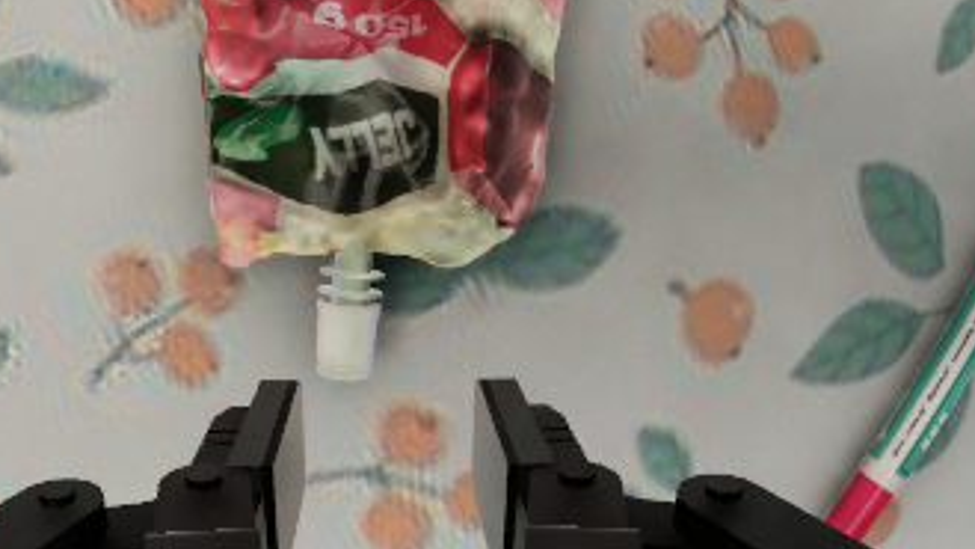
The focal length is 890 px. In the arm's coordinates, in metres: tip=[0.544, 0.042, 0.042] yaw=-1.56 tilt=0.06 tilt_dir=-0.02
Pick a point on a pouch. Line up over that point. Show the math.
Pouch: at (392, 114)
Going straight down, the gripper lands at: (384, 310)
Gap right in the image ≈ 0.002 m
Gap up in the image ≈ 0.055 m
Image right, in the arm's axes = (cos(yaw), sin(yaw)) = (cos(-1.56), sin(-1.56)) = (0.011, -1.000)
Image up, in the arm's axes = (-sin(yaw), cos(yaw)) = (1.000, 0.011)
Move = gap right × image right + gap up × image up = 0.002 × (0.011, -1.000) + 0.055 × (1.000, 0.011) = (0.055, -0.001) m
Goal = tip + move = (0.544, 0.042) + (0.055, -0.001) = (0.599, 0.041) m
Length of the move = √(0.055² + (-0.001)²) = 0.055 m
Already lined up (within 0.02 m)? 0.055 ≥ 0.02, so no
